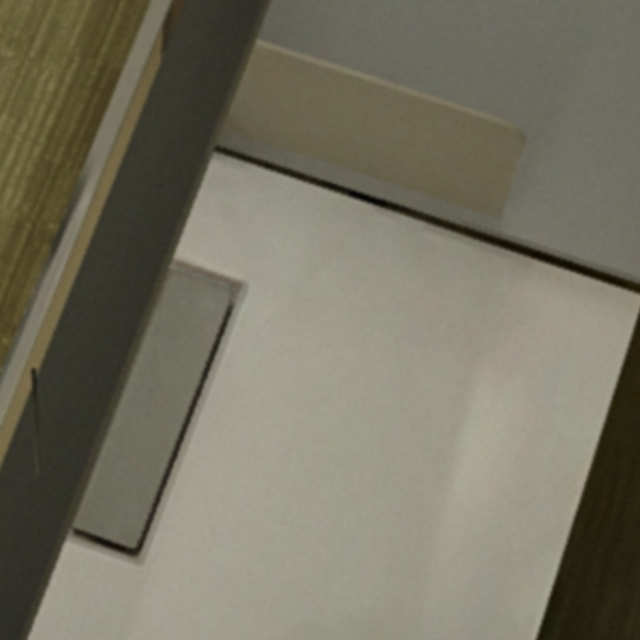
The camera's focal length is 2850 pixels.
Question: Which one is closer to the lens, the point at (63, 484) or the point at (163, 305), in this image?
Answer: point at (63, 484)

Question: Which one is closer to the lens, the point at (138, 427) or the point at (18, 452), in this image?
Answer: point at (18, 452)

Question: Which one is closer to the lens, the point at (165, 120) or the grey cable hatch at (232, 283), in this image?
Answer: point at (165, 120)

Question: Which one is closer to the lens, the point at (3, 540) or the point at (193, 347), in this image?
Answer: point at (3, 540)

